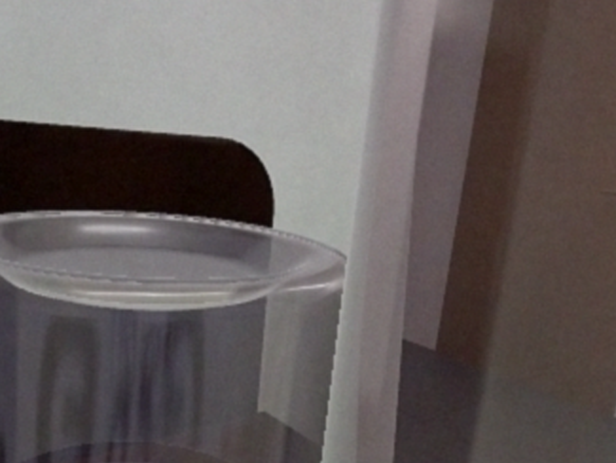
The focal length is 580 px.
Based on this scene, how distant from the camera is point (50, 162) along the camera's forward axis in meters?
0.150

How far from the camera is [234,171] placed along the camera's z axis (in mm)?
197

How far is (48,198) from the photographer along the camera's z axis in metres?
0.151

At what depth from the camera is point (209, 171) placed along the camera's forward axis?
7.47 inches

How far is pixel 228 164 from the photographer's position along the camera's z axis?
19.5cm

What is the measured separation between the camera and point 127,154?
0.167 metres

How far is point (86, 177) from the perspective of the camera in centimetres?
15.9
